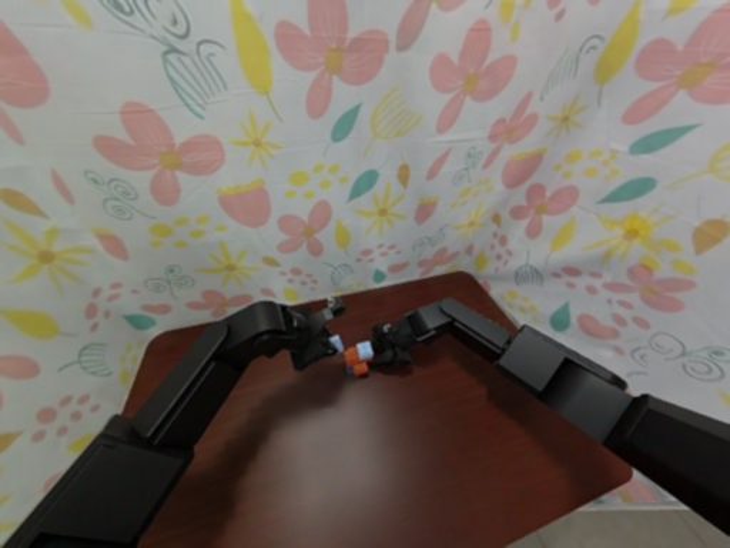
1. How far away does the surface at (x=311, y=545) sit from the point where this was shot? Round it. Tell me briefly.
39 centimeters or so.
2. Depth to the surface at (x=243, y=498), please. Round it. Tell me briefly.
Somewhere near 42 centimeters.
3. Which one is closer to the lens, the surface at (x=419, y=383) or the surface at (x=494, y=521), in this image? Tell me briefly.
The surface at (x=494, y=521).
4. farther from camera: the surface at (x=183, y=350) or the surface at (x=238, y=337)? Tell me briefly.
The surface at (x=183, y=350), I'd say.
